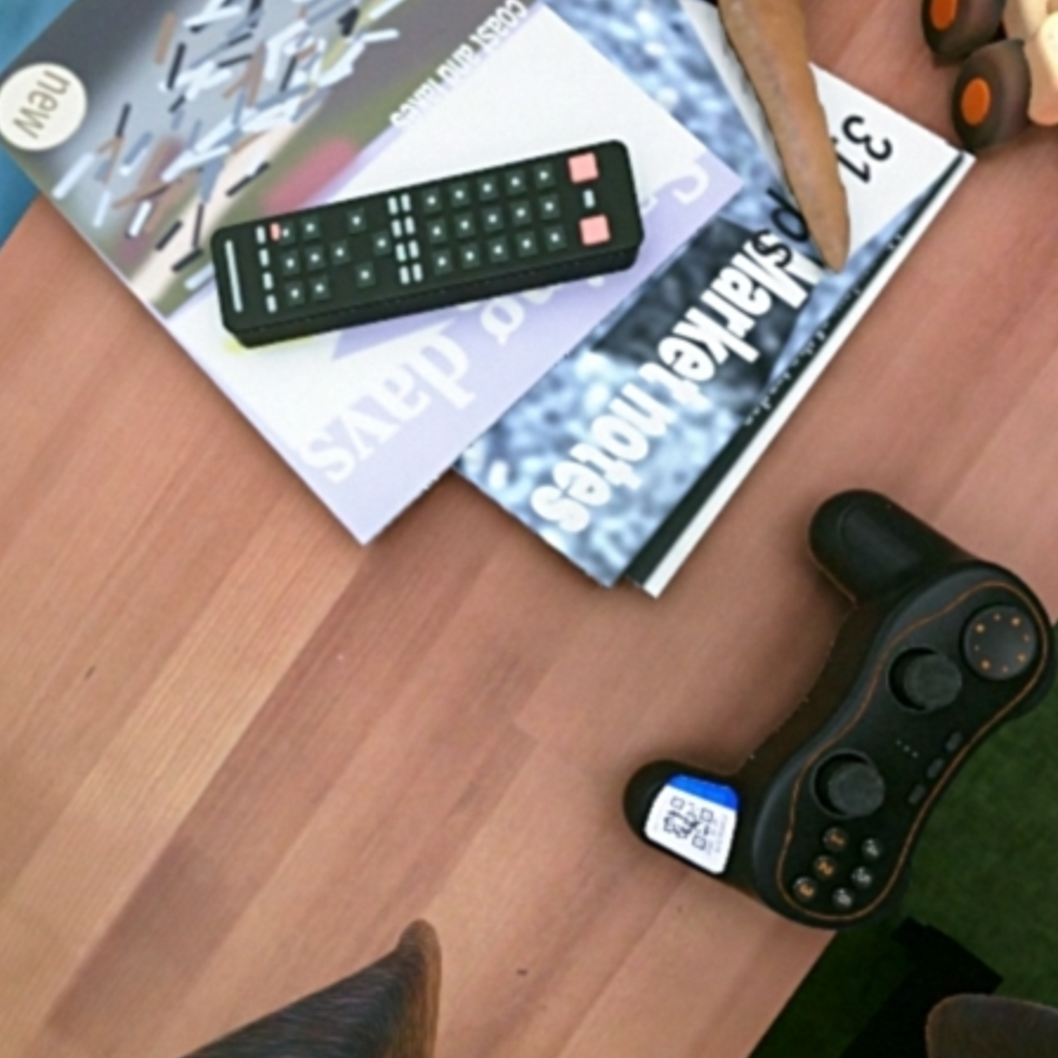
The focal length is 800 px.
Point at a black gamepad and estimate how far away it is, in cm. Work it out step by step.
Position in the image: (823, 837)
Endpoints: (732, 888), (967, 550)
Size in pixels = √((967 - 732)² + (888 - 550)²) = 412 px
Actual size ≈ 13.7 cm
Distance from the camera = focal length × actual size / size in pixels = 800 × 13.7 / 412 = 26.6 cm
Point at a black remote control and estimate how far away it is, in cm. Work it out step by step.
Position in the image: (348, 244)
Endpoints: (217, 291), (637, 201)
Size in pixels = √((637 - 217)² + (291 - 201)²) = 430 px
Actual size ≈ 16.0 cm
Distance from the camera = focal length × actual size / size in pixels = 800 × 16.0 / 430 = 29.8 cm
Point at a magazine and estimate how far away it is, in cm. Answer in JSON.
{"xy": [660, 353], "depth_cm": 31.0}
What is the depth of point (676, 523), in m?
0.311
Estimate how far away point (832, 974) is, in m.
0.731
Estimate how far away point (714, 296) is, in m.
0.309
